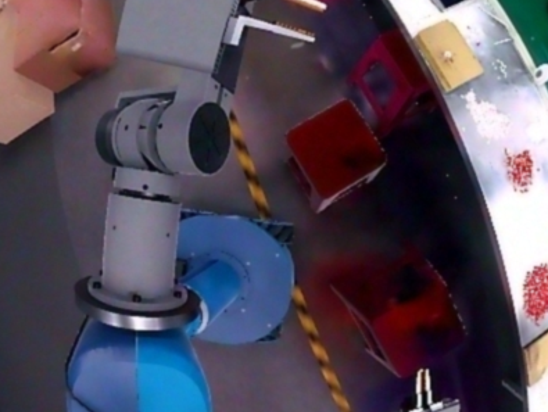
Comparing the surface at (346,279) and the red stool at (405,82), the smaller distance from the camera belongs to the red stool at (405,82).
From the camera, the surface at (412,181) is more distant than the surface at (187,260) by 0.18m.
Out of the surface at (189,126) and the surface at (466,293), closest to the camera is the surface at (189,126).
